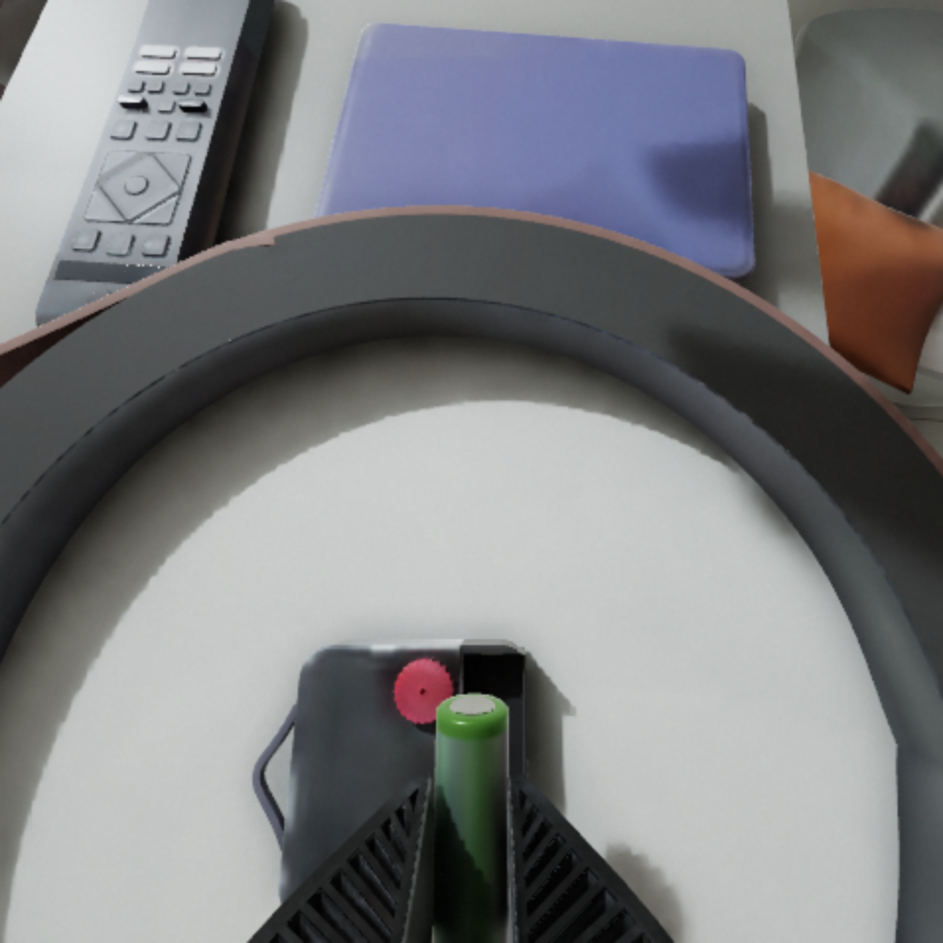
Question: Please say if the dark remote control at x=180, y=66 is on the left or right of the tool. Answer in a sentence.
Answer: To center on the dark remote control, the arm must translate left.

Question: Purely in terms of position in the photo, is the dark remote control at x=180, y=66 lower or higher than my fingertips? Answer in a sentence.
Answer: In the photo, the dark remote control at x=180, y=66 appears higher than the fingertips.

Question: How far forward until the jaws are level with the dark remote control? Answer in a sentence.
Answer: Only counting the approach direction, the dark remote control is forward of the fingertip plane by 0.139 m.

